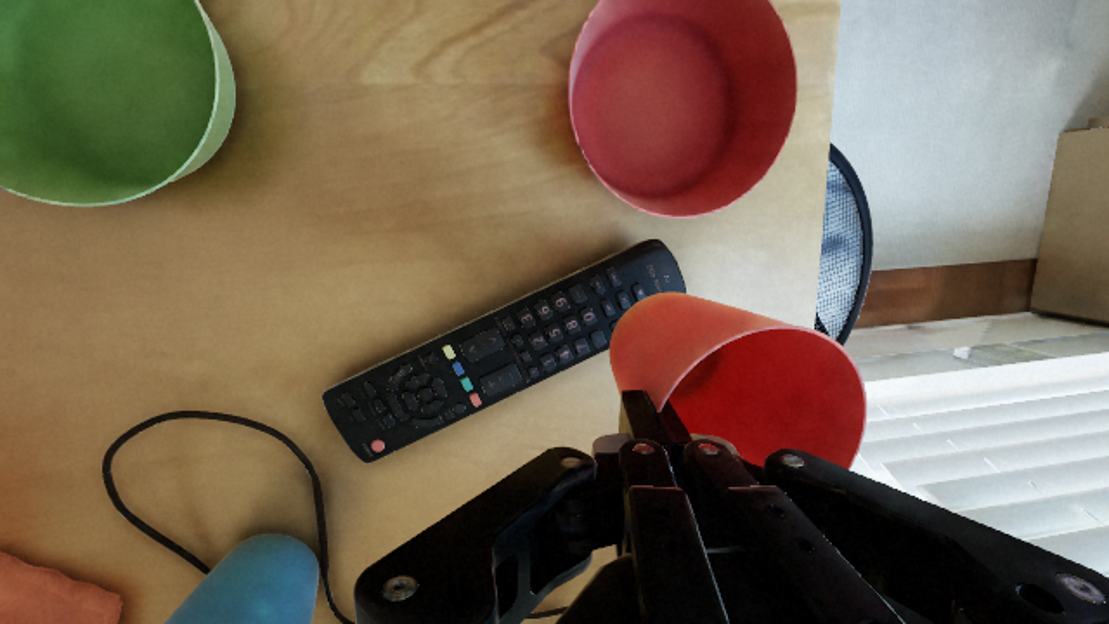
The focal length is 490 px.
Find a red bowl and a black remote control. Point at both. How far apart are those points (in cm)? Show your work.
Red bowl: at (707, 122), depth ≈ 29.1 cm
Black remote control: at (390, 404), depth ≈ 27.3 cm
Gap across the image ≈ 24.4 cm
Depth gap = 29.1 − 27.3 = 1.8 cm
Distance = √(gap across the image² + depth gap²) = √(24.4² + 1.8²) = 24.5 cm
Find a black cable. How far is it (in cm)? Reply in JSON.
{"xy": [317, 508], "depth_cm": 30.1}
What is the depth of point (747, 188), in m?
0.260
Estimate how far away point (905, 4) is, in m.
1.075
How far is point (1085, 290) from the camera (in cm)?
118.6
